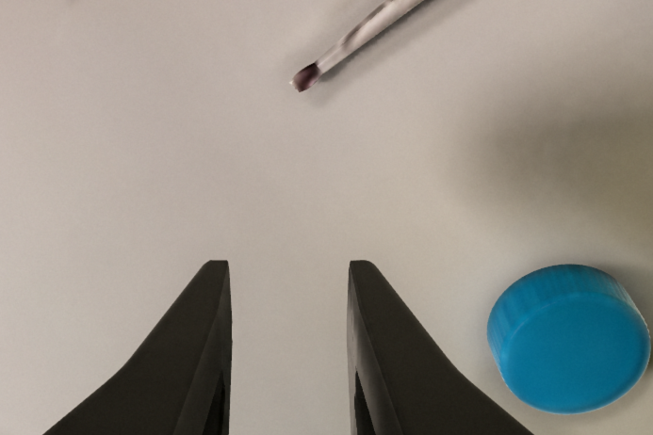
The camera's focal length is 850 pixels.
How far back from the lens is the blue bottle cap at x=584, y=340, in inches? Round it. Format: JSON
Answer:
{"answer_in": 7}
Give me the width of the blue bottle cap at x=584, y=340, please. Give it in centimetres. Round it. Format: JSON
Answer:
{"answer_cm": 3}
